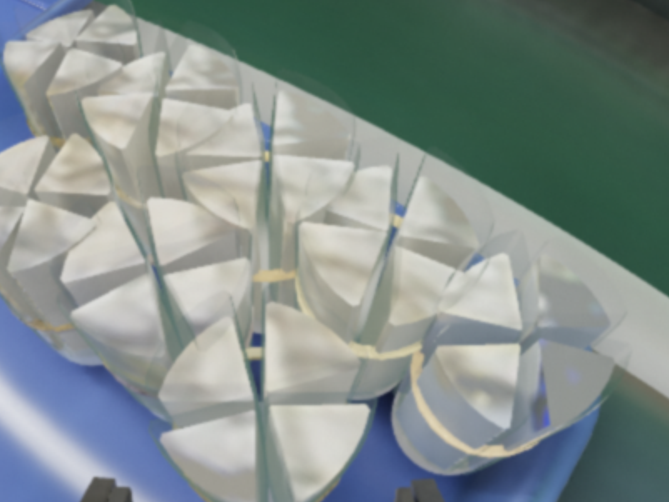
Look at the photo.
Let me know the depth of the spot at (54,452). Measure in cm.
roughly 16.9 centimetres
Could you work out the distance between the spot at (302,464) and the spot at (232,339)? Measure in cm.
roughly 3.0 centimetres
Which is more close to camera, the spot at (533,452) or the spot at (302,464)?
the spot at (302,464)
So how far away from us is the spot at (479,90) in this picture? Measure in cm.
roughly 40.8 centimetres
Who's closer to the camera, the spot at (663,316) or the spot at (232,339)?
the spot at (232,339)
